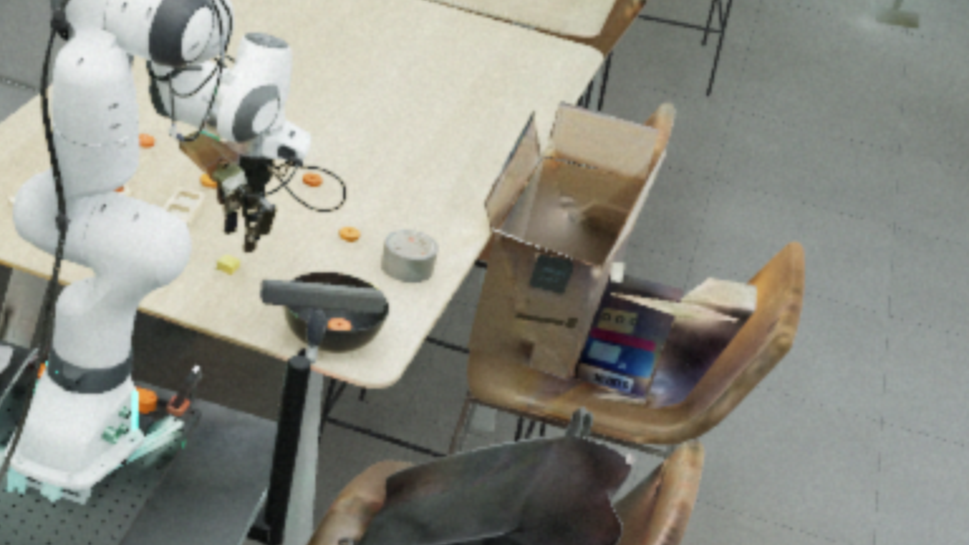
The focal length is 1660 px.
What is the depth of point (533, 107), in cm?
341.8
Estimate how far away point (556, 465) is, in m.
2.557
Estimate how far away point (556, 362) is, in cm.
310.6
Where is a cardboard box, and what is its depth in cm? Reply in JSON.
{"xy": [536, 273], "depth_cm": 301.4}
